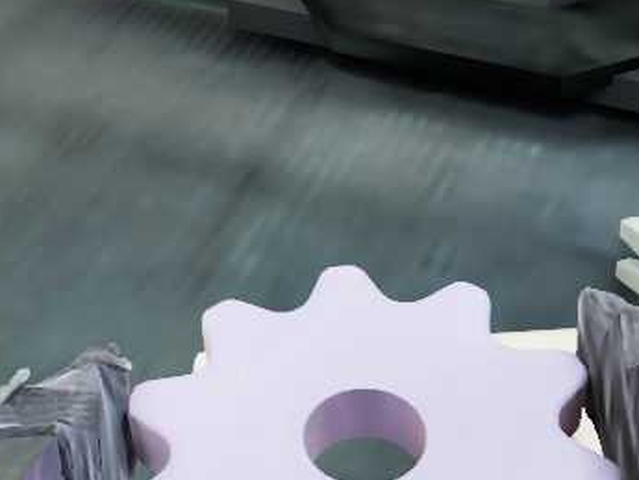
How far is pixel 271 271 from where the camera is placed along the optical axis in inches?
15.56

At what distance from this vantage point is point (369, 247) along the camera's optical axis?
1.317ft

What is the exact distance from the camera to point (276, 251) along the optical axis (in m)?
0.40

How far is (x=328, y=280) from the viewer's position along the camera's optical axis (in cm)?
15.2

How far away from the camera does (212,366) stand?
14.2cm

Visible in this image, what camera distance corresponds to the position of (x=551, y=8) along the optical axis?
44.5cm

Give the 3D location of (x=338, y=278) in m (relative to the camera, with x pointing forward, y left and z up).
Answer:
(0.152, -0.002, -0.005)

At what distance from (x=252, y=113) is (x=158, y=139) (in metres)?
0.04

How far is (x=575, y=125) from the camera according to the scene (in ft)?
1.45

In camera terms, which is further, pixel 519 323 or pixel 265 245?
pixel 265 245

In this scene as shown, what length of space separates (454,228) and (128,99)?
0.14 metres

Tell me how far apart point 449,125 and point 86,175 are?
0.13 metres

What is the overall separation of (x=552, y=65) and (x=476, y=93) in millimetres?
46

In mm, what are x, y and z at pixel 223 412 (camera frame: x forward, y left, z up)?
(137, 11, -19)

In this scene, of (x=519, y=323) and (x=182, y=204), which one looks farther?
(x=182, y=204)

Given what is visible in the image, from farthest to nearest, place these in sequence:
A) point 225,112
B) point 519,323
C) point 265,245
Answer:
point 225,112
point 265,245
point 519,323

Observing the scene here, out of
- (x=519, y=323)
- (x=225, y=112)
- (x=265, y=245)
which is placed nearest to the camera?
(x=519, y=323)

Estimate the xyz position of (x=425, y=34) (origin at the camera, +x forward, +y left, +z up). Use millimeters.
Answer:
(436, -37, 72)

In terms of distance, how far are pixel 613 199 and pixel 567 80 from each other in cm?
4.2

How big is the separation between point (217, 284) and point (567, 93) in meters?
0.14

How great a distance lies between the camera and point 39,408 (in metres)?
0.12

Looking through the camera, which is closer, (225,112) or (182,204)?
(182,204)

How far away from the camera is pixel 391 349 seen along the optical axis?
144 millimetres
